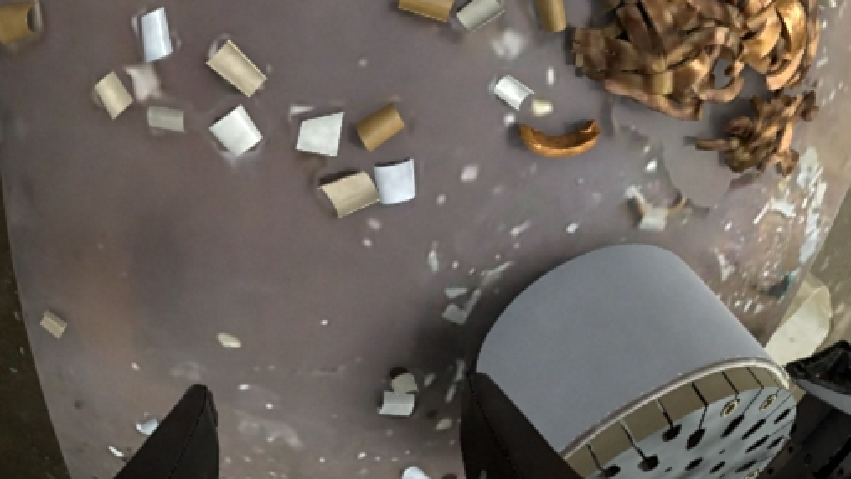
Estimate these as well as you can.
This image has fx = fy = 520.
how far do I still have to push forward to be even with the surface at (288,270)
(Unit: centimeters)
11.1 cm
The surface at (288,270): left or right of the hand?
Left
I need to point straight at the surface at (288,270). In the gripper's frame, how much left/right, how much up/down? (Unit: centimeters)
Left by 2.3 cm, down by 5.4 cm
